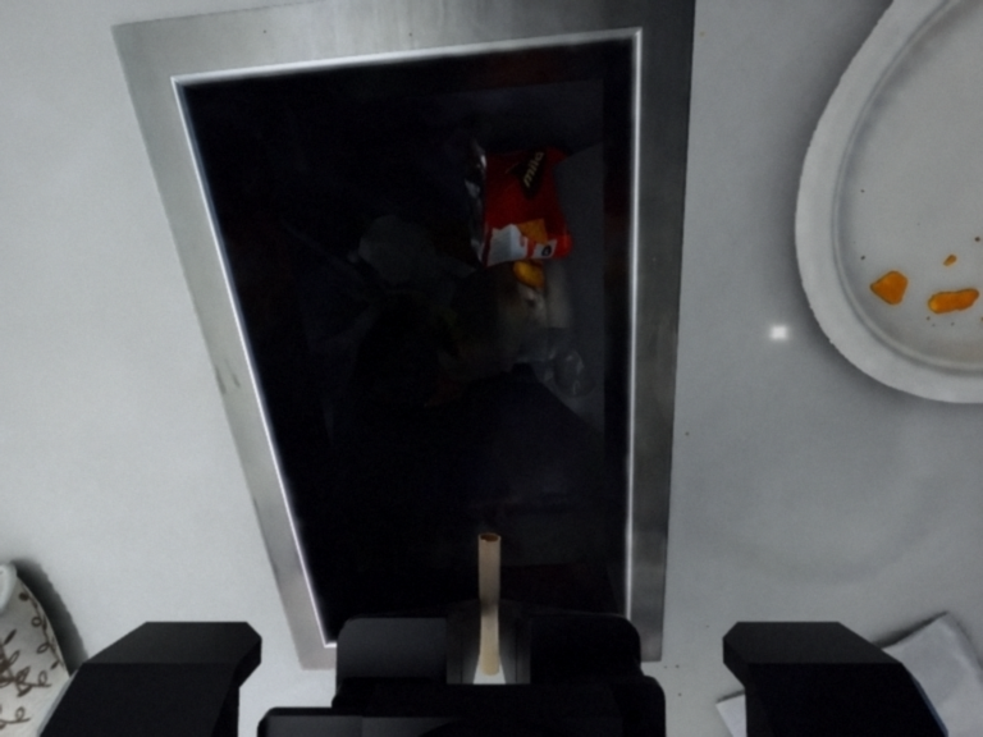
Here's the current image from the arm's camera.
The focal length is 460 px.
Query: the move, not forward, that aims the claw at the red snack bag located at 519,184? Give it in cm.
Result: 2.6 cm to the right and 29.2 cm up
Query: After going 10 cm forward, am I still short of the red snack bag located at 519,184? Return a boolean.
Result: true
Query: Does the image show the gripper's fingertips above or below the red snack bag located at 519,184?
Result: below
